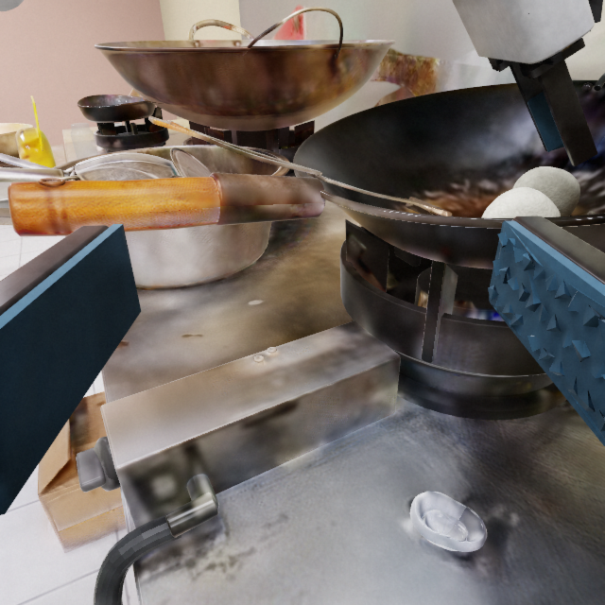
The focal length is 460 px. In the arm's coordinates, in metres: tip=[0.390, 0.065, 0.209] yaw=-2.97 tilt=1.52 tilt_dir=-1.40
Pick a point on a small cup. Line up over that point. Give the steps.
Small cup: pixel (463, 522)
Going straight down, the gripper lands: below the picture
Gap right in the picture ≈ 0.105 m
Gap up in the picture ≈ 0.113 m
Picture right, in the arm's axes = (cos(yaw), sin(yaw)) = (cos(-2.97), sin(-2.97)) = (-0.985, -0.171)
Picture up, in the arm's axes = (-sin(yaw), cos(yaw)) = (0.171, -0.985)
Move = gap right × picture right + gap up × picture up = 0.105 × (-0.985, -0.171) + 0.113 × (0.171, -0.985) = (-0.084, -0.129) m
Target = tip + move = (0.390, 0.065) + (-0.084, -0.129) = (0.306, -0.064) m
Length of the move = √((-0.084)² + (-0.129)²) = 0.154 m
Lined up before moving (within 0.02 m)? 0.154 ≥ 0.02, so no
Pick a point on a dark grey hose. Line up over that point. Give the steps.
Dark grey hose: pixel (157, 531)
Going straight down, the gripper lands: below the picture
Gap right in the picture ≈ -0.104 m
Gap up in the picture ≈ 0.098 m
Picture right, in the arm's axes = (cos(yaw), sin(yaw)) = (cos(-2.97), sin(-2.97)) = (-0.985, -0.171)
Picture up, in the arm's axes = (-sin(yaw), cos(yaw)) = (0.171, -0.985)
Move = gap right × picture right + gap up × picture up = -0.104 × (-0.985, -0.171) + 0.098 × (0.171, -0.985) = (0.119, -0.079) m
Target = tip + move = (0.390, 0.065) + (0.119, -0.079) = (0.509, -0.014) m
Length of the move = √(0.119² + (-0.079)²) = 0.143 m
Lined up before moving (within 0.02 m)? 0.143 ≥ 0.02, so no
